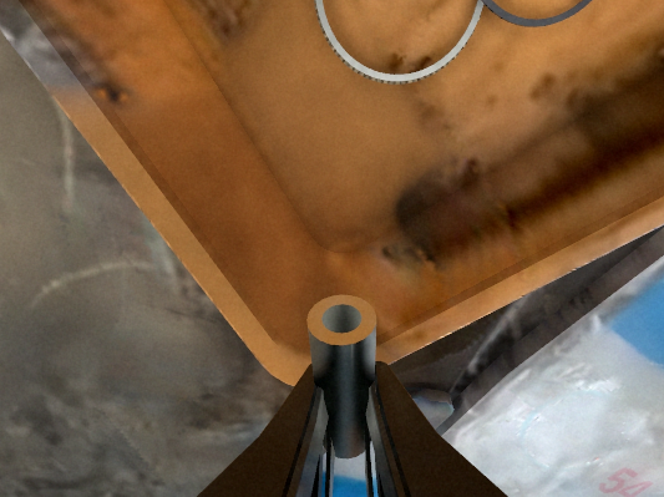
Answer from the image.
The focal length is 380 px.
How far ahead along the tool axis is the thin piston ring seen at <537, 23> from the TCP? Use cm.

approx. 6.6 cm

